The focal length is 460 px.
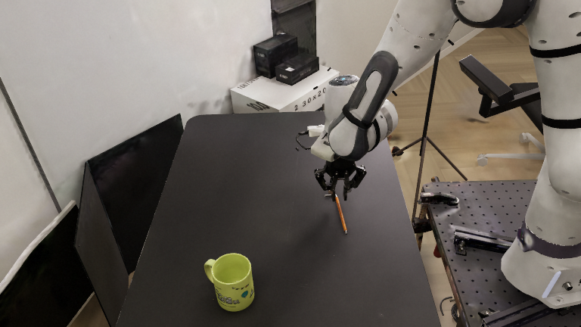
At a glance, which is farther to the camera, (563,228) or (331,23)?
(331,23)

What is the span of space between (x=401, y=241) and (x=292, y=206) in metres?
0.31

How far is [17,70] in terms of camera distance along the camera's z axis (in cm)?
144.5

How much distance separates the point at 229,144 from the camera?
60.77 inches

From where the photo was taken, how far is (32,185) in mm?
1622

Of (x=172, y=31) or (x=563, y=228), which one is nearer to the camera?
(x=563, y=228)

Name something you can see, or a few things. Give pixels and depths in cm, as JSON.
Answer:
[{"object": "black box", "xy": [296, 70], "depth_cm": 209.7}, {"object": "yellow green mug", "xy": [240, 287], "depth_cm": 97.5}]

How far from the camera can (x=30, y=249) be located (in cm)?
148.0

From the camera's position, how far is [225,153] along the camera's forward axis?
150.2 cm

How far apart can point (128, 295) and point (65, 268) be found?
745 mm

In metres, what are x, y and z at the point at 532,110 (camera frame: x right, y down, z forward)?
(1.157, -0.251, 2.214)

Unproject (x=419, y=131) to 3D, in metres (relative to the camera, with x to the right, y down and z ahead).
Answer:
(0.814, -0.203, 2.929)

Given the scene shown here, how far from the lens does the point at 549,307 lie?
94.0 centimetres

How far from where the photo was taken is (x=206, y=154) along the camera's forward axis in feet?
4.93

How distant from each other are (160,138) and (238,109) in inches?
15.54

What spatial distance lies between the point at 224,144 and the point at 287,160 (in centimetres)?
23.5

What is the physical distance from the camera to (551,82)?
0.73 metres

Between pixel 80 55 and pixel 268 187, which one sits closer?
pixel 268 187
